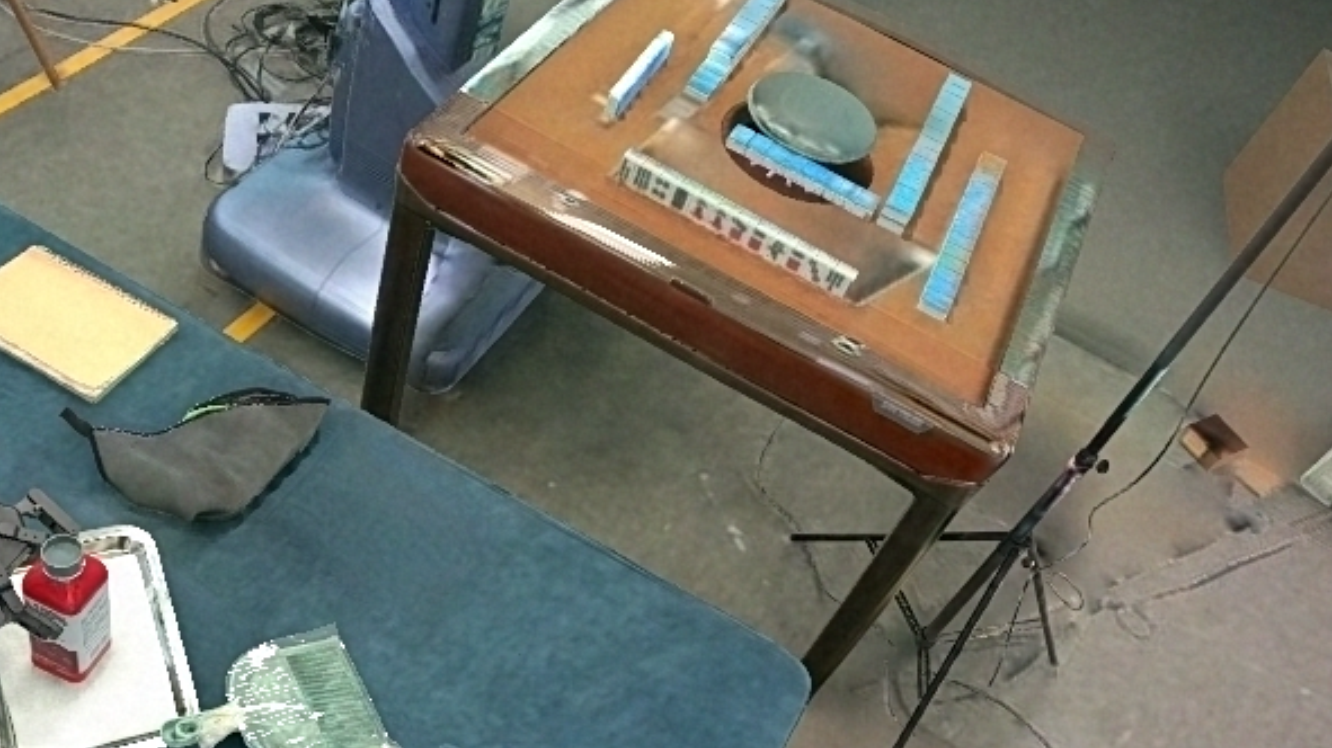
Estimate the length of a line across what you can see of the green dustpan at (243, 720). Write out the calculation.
Actual span ≈ 20.7 cm
Endpoints: (163, 743), (364, 687)
Span in the image = sqrt((364 - 163)^2 + (743 - 687)^2) = 209 px
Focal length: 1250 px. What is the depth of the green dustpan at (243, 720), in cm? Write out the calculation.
Depth = focal length * actual span / span in the image = 1250 * 20.7 / 209 = 123.8 cm
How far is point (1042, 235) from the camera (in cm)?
210.3
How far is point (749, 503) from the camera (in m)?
2.57
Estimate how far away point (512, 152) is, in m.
1.91
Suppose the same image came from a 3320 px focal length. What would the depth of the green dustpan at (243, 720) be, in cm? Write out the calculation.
Depth = focal length * actual span / span in the image = 3320 * 20.7 / 209 = 328.8 cm
